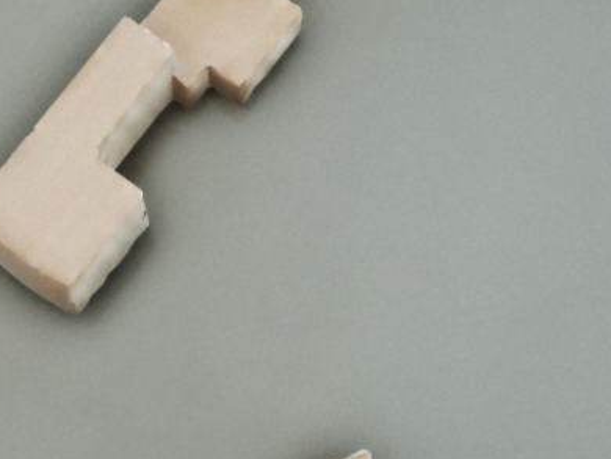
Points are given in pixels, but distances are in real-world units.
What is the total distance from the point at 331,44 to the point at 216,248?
0.074ft

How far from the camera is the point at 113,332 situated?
0.127 meters

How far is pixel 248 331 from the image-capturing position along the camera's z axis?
12.7 cm

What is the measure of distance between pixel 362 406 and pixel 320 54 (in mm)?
33

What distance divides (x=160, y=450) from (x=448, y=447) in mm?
26

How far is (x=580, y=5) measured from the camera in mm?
136

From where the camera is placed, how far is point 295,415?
126 mm

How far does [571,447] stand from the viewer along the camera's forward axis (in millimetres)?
126

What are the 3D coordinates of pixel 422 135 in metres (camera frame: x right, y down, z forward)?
(0.011, -0.009, 0.132)

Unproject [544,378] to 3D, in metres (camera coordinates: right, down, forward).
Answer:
(0.021, 0.013, 0.128)

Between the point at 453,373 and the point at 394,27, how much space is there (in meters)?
0.033

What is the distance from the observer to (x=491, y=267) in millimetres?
130

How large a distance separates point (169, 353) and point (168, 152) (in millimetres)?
19

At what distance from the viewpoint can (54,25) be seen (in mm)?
133

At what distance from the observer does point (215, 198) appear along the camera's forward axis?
130mm

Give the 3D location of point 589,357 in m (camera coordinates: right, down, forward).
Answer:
(0.026, 0.012, 0.128)

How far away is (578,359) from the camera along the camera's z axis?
128 millimetres
